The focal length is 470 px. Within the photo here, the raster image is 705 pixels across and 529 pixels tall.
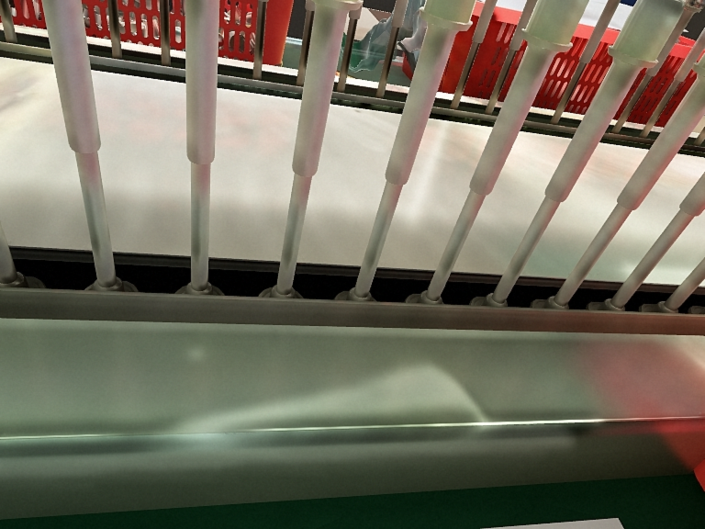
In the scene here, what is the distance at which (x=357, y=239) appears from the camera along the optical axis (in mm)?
366

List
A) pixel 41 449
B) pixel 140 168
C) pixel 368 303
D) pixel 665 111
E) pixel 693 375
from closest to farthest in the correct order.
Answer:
pixel 41 449, pixel 368 303, pixel 693 375, pixel 140 168, pixel 665 111

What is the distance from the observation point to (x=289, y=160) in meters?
0.441

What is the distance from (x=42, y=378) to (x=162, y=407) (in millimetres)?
58

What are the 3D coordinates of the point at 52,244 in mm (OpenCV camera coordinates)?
(-187, -12, 295)

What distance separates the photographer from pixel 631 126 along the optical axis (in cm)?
77.2

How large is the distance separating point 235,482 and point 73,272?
6.20 inches

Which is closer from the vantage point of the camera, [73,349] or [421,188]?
[73,349]

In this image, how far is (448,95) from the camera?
2.312 feet

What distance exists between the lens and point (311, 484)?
265mm

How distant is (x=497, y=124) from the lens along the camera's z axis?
0.246 meters

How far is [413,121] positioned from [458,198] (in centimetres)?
22.7

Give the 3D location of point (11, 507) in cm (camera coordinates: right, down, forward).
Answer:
(-16.6, 11.8, 23.1)

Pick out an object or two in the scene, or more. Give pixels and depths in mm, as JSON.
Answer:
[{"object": "peg", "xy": [643, 35], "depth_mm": 221}]

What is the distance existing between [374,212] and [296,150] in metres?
0.172

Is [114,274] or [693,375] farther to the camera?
[693,375]

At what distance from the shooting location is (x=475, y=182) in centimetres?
26.6

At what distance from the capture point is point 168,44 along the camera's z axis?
52.2cm
